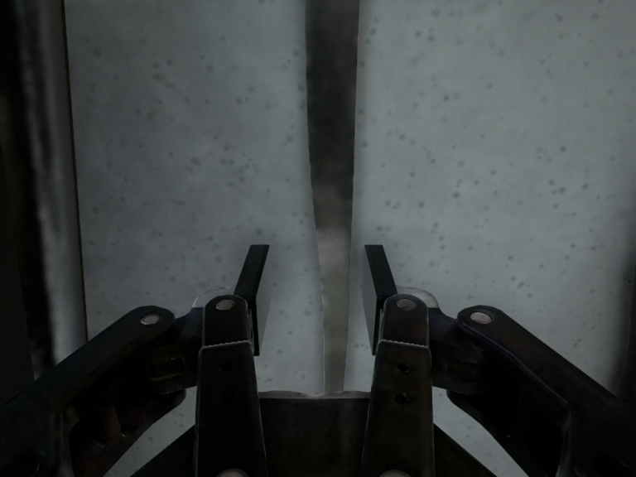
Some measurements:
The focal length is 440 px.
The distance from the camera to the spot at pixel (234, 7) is 14 centimeters.
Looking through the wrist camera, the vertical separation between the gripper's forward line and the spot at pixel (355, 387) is 7 centimeters down.
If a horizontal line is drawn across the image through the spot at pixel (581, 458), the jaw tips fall above it.
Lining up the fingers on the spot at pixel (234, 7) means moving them 3 centimeters to the left and 9 centimeters up.
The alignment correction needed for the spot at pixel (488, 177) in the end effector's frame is 7 centimeters to the right and 3 centimeters up.
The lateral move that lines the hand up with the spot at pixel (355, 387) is 2 centimeters to the right.
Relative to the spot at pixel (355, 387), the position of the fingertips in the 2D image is higher.
